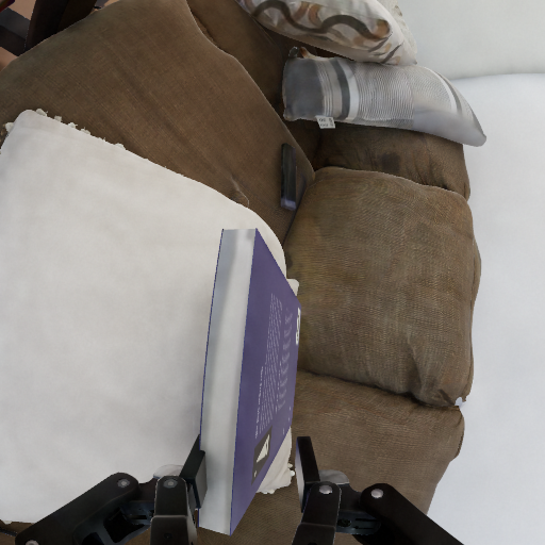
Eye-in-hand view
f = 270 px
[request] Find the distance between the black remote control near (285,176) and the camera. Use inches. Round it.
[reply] 21
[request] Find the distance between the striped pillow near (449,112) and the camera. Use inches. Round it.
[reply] 21
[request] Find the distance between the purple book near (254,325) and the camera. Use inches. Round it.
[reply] 5
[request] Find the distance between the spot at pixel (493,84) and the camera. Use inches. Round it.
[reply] 32
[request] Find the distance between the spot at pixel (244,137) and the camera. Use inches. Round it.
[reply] 19
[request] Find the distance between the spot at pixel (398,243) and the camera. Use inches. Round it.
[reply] 19
